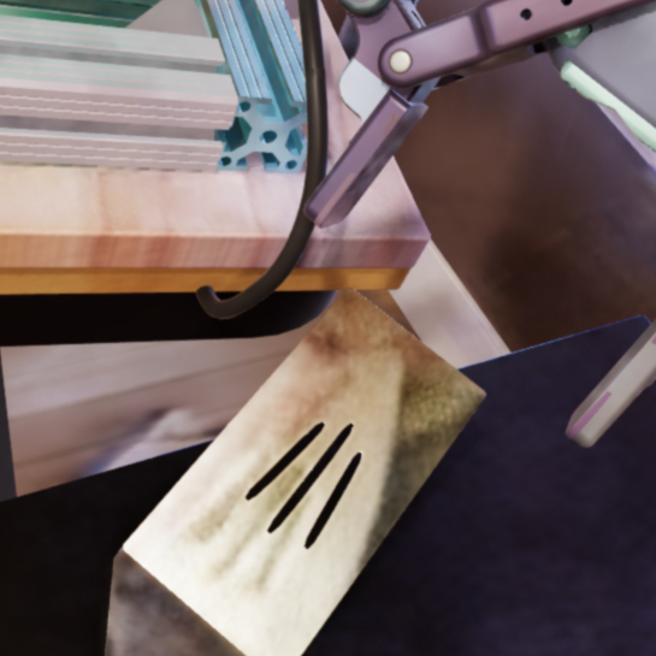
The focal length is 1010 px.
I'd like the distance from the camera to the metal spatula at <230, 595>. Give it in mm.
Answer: About 269 millimetres
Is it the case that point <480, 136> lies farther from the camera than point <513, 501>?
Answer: Yes
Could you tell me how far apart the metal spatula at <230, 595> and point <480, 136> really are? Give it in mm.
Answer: About 1076 millimetres
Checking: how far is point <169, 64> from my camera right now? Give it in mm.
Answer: About 377 millimetres
